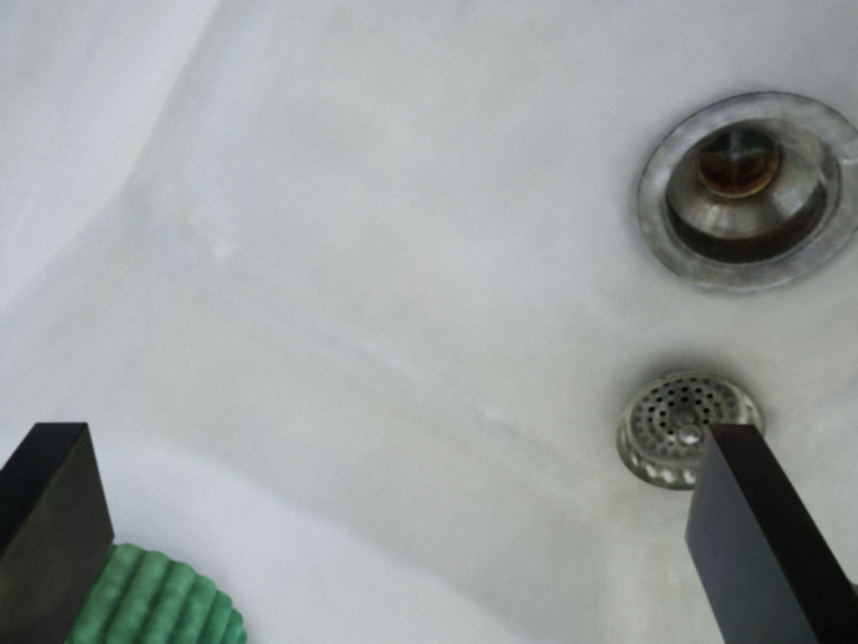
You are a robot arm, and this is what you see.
* **hand move to pixel (70, 56):** left: 0.092 m / up: 0.030 m / forward: 0.123 m
* **the steel sink strainer lateral position vs fingertips:** right: 0.157 m
* **the steel sink strainer along-axis offset from the jaw tips:** 0.290 m
* **range to pixel (580, 186):** 0.430 m
* **pixel (301, 54) distance along gripper axis:** 0.308 m
